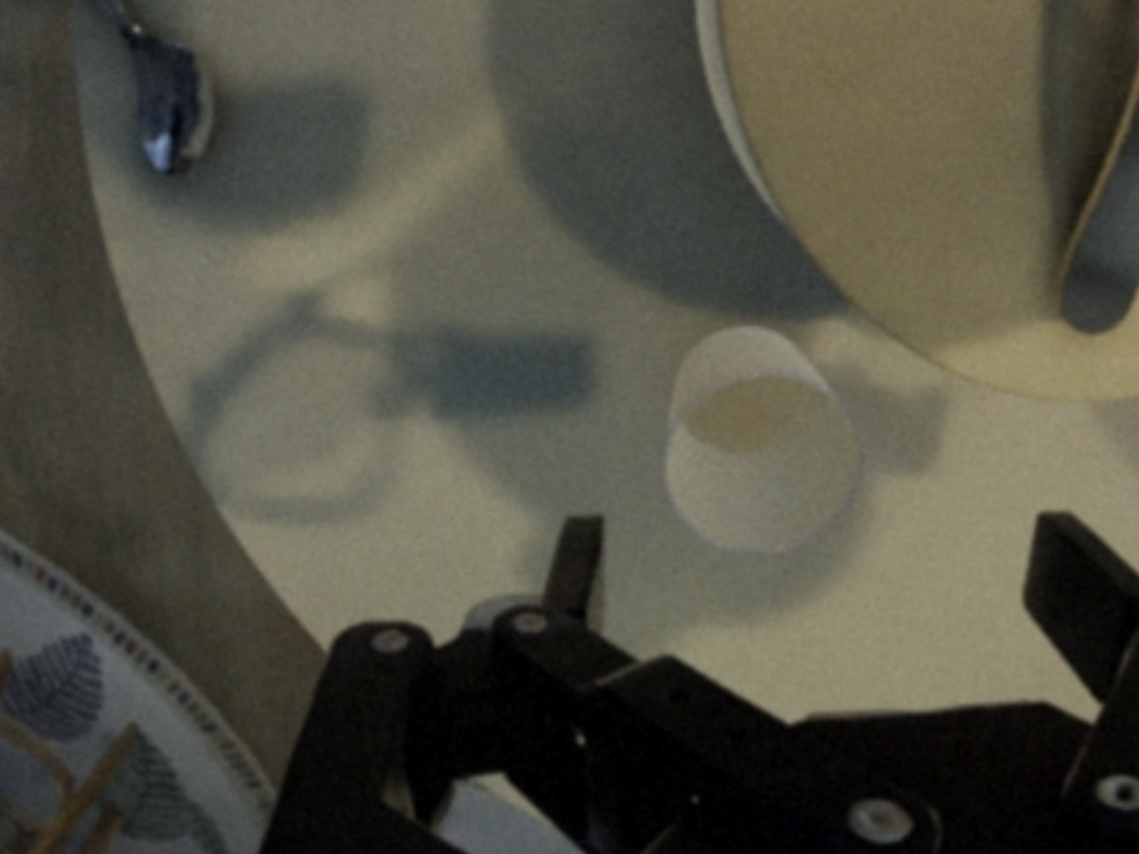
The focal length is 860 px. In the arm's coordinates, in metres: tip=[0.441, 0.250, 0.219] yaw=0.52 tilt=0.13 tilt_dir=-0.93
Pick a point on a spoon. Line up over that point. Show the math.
Spoon: pixel (189, 109)
Spot straight below the gripper: (733, 293)
Error right in the image ≈ -0.210 m
Error up in the image ≈ 0.079 m
Image right, in the arm's axes = (cos(yaw), sin(yaw)) = (cos(0.52), sin(0.52)) = (0.868, 0.497)
Image up, in the arm's axes = (-sin(yaw), cos(yaw)) = (-0.497, 0.868)
Move = error right × image right + error up × image up = -0.210 × (0.868, 0.497) + 0.079 × (-0.497, 0.868) = (-0.222, -0.036) m
Goal = tip + move = (0.441, 0.250) + (-0.222, -0.036) = (0.219, 0.214) m
Distance to move = √((-0.222)² + (-0.036)²) = 0.225 m
Lined up before moving (within 0.02 m)? 0.225 ≥ 0.02, so no
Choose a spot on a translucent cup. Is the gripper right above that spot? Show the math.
Translucent cup: pixel (780, 473)
Spot straight below the gripper: (733, 293)
Error right in the image ≈ 0.020 m
Error up in the image ≈ -0.067 m
Image right, in the arm's axes = (cos(yaw), sin(yaw)) = (cos(0.52), sin(0.52)) = (0.868, 0.497)
Image up, in the arm's axes = (-sin(yaw), cos(yaw)) = (-0.497, 0.868)
Move = error right × image right + error up × image up = 0.020 × (0.868, 0.497) + (-0.067) × (-0.497, 0.868) = (0.051, -0.048) m
Goal = tip + move = (0.441, 0.250) + (0.051, -0.048) = (0.492, 0.202) m
Distance to move = √(0.051² + (-0.048)²) = 0.070 m
Lined up (within 0.02 m)? 0.070 ≥ 0.02, so no
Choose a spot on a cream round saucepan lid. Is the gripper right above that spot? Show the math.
Cream round saucepan lid: pixel (1032, 106)
Spot straight below the gripper: (733, 293)
Error right in the image ≈ 0.052 m
Error up in the image ≈ 0.085 m
Image right, in the arm's axes = (cos(yaw), sin(yaw)) = (cos(0.52), sin(0.52)) = (0.868, 0.497)
Image up, in the arm's axes = (-sin(yaw), cos(yaw)) = (-0.497, 0.868)
Move = error right × image right + error up × image up = 0.052 × (0.868, 0.497) + 0.085 × (-0.497, 0.868) = (0.003, 0.100) m
Goal = tip + move = (0.441, 0.250) + (0.003, 0.100) = (0.444, 0.350) m
Distance to move = √(0.003² + 0.100²) = 0.100 m
Lined up (within 0.02 m)? 0.100 ≥ 0.02, so no
